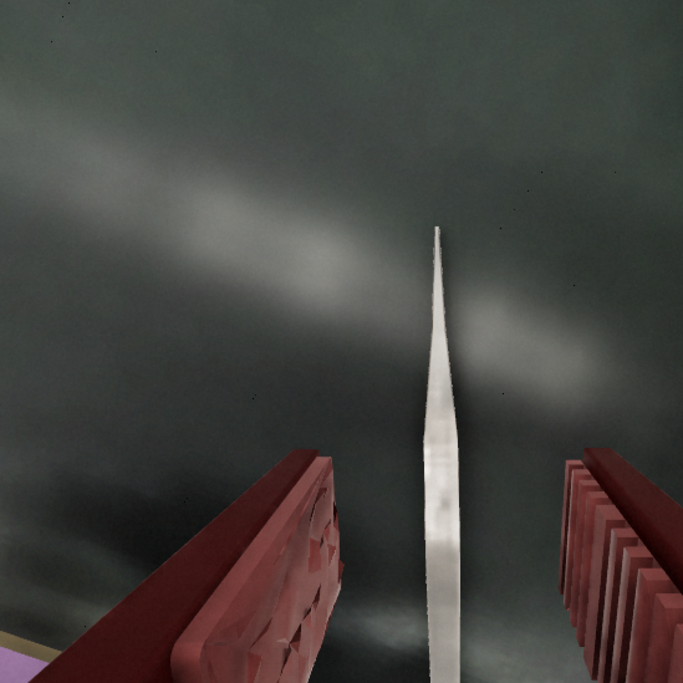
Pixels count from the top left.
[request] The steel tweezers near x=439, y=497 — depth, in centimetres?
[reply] 13.0
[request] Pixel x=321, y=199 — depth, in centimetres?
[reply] 13.3
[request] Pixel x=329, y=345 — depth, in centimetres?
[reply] 13.5
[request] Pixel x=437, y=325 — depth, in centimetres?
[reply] 12.6
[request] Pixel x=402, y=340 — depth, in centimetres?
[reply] 13.2
